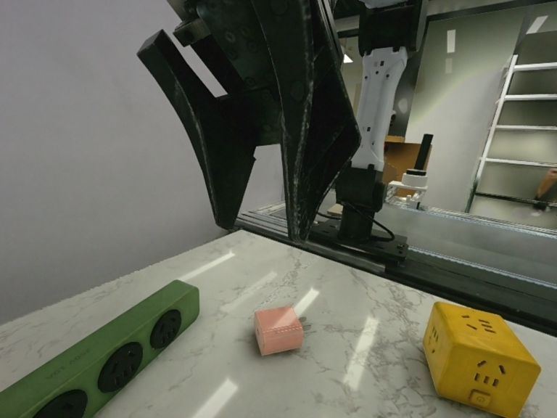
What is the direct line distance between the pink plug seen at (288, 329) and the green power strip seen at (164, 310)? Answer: roughly 0.122 meters
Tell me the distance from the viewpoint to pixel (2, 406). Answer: roughly 0.144 meters
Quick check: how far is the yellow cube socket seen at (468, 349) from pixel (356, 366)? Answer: roughly 0.098 meters
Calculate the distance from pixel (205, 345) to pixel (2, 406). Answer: roughly 0.140 meters
